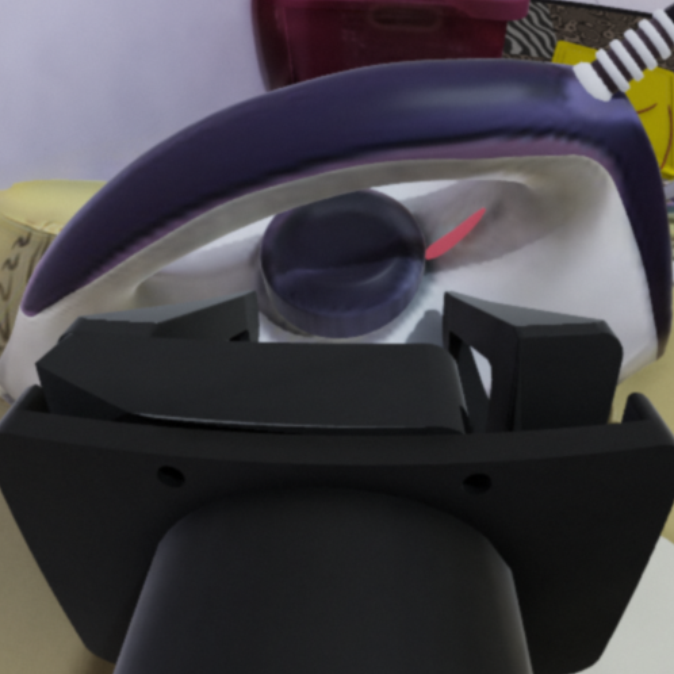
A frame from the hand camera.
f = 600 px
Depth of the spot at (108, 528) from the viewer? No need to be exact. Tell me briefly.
Its depth is about 0.09 m.
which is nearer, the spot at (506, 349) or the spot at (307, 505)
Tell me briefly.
The spot at (307, 505) is closer to the camera.
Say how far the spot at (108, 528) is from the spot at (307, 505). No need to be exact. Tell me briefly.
~0.03 m
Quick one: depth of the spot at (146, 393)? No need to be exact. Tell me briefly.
That's 0.09 m.
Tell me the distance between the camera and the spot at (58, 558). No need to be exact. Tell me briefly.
Around 0.09 m.
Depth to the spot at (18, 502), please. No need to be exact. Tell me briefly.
It's 0.08 m away.
